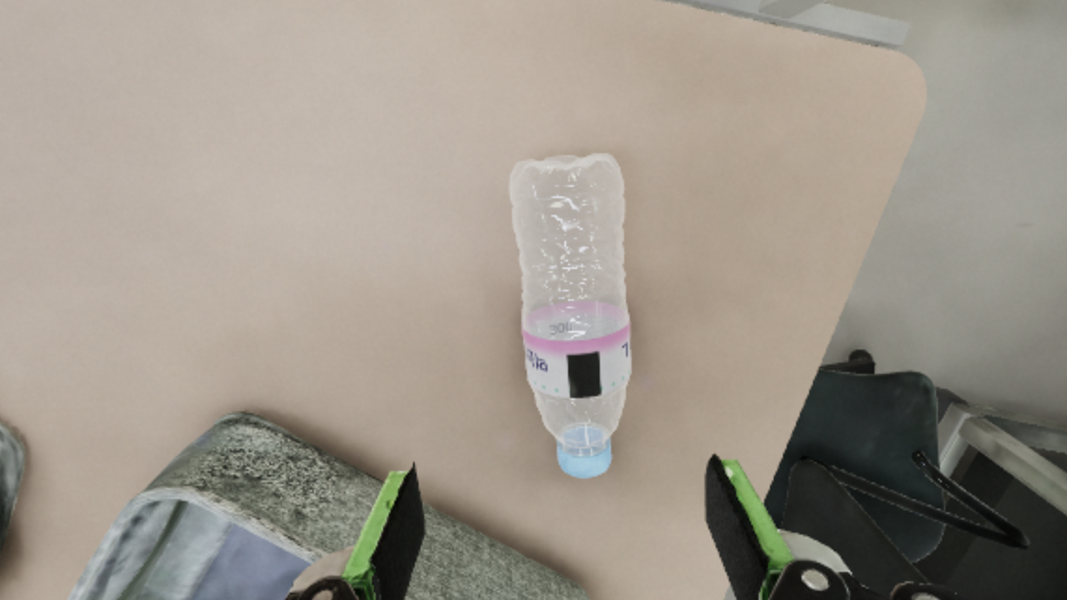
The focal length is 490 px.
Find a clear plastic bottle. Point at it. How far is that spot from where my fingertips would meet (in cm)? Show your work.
Where the fingertips would meet: pixel (561, 468), depth ~ 15.7 cm
Clear plastic bottle: pixel (576, 348), depth ~ 22.5 cm
Ahead = object depth - fingertip depth = 22.5 - 15.7 = 6.8 cm
Right of the fingertips ~ 0.9 cm
Down from the fingertips ~ -3.2 cm
Straight-line distance = sqrt(ahead**2 + right**2 + down**2) = sqrt(6.8**2 + 0.9**2 + (-3.2)**2) = 7.6 cm
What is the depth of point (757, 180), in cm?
25.3
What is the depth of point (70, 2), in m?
0.23
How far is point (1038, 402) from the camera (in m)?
1.30
